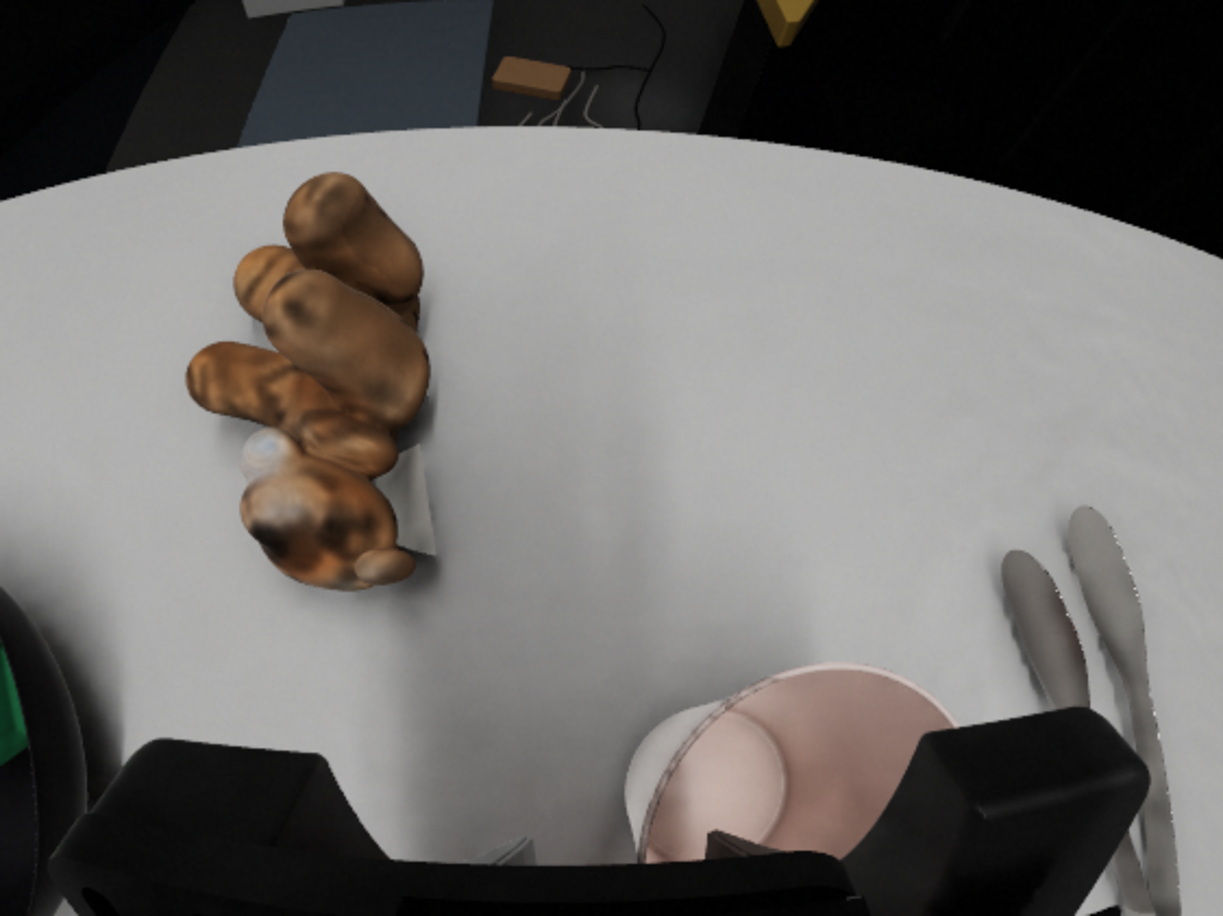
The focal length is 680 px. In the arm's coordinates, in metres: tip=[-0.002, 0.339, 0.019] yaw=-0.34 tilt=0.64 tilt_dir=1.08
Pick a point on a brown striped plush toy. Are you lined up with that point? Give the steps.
Brown striped plush toy: at (336, 336)
Where the gripper would land, going straight down: (589, 792)
Offset right in the picture ≈ -0.076 m
Offset up in the picture ≈ 0.135 m
Picture right, in the arm's axes = (cos(yaw), sin(yaw)) = (cos(-0.34), sin(-0.34)) = (0.943, -0.333)
Picture up, in the arm's axes = (-sin(yaw), cos(yaw)) = (0.333, 0.943)
Move = offset right × picture right + offset up × picture up = -0.076 × (0.943, -0.333) + 0.135 × (0.333, 0.943) = (-0.027, 0.153) m
Target = tip + move = (-0.002, 0.339) + (-0.027, 0.153) = (-0.029, 0.492) m
Distance to move = √((-0.027)² + 0.153²) = 0.155 m
Lined up (within 0.02 m)? 0.155 ≥ 0.02, so no
